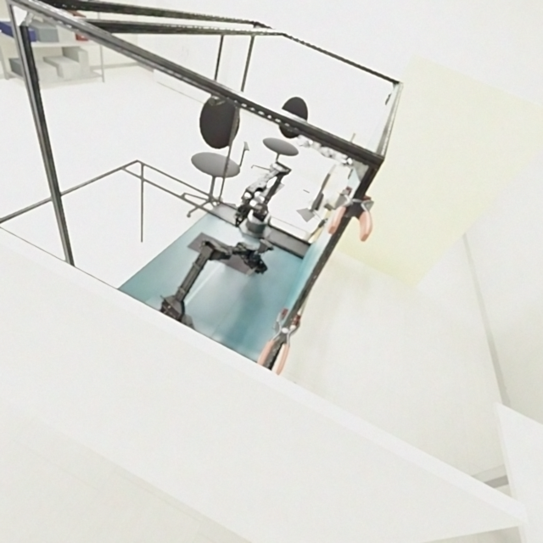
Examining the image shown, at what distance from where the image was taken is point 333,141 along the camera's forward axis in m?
0.514

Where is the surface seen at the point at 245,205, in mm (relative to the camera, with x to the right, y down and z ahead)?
(-141, -357, 1658)

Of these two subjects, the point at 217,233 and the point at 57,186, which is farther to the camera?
the point at 217,233

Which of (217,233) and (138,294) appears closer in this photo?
(138,294)

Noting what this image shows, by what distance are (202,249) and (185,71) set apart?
2.220 feet

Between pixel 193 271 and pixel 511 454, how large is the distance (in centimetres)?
163.5

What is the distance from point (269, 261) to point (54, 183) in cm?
116.5

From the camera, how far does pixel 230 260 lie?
171.8 centimetres

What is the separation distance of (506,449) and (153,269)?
1.873 meters

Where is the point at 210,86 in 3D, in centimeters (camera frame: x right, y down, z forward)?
(-10.7, -32.6, 53.9)

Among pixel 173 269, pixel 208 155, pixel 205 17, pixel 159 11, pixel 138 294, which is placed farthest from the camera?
pixel 208 155

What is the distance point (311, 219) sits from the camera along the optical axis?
92.54 inches

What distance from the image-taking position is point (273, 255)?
1.877 m

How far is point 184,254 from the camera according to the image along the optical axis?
1.661 meters

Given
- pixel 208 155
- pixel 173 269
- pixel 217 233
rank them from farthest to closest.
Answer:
1. pixel 208 155
2. pixel 217 233
3. pixel 173 269

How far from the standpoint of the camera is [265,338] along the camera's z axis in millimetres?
1424

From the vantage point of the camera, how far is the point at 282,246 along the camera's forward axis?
1.946m

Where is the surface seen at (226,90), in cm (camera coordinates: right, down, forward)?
(-7.8, -31.3, 52.7)

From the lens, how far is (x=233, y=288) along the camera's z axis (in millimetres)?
1595

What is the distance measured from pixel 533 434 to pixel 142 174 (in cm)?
278.3

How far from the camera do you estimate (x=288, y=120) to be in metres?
0.520

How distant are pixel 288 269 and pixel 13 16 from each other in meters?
1.455
